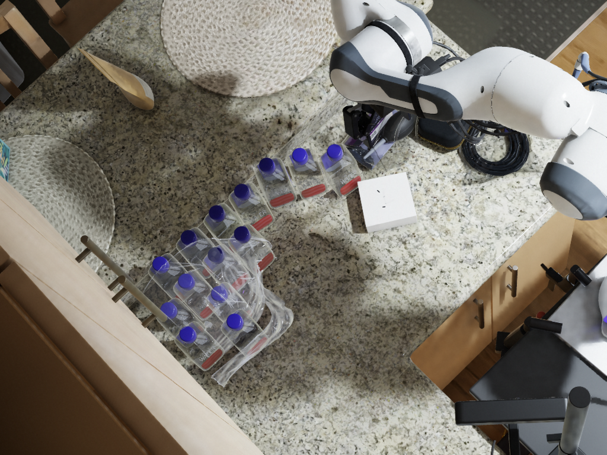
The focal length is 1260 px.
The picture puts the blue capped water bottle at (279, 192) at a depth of 2.55 meters.
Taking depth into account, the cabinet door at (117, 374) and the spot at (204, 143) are 1.68 meters apart.
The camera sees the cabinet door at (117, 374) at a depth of 0.92 meters.
